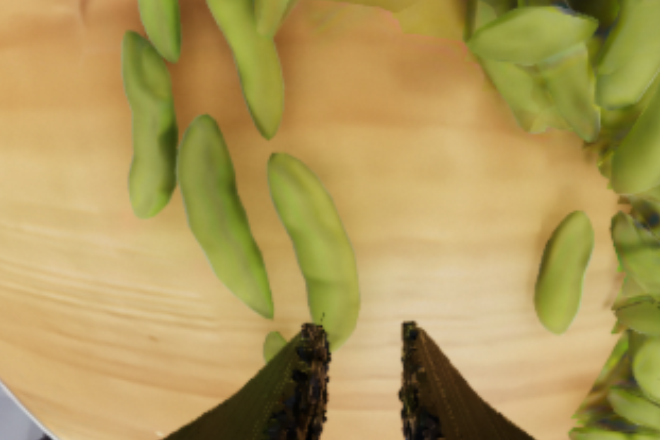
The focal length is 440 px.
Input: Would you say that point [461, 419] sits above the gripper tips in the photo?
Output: no
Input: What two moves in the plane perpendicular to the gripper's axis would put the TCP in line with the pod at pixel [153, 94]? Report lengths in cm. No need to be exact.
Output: left 4 / up 5
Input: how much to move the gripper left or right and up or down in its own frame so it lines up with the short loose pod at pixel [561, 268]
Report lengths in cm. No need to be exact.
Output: right 5 / up 1
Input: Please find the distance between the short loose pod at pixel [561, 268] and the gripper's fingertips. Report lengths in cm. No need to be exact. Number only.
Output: 5
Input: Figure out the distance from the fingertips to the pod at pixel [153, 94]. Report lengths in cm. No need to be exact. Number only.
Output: 7
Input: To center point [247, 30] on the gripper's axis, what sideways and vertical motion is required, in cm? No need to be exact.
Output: left 2 / up 7
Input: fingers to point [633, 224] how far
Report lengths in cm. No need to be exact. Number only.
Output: 8
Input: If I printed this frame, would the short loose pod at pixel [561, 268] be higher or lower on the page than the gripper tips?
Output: higher
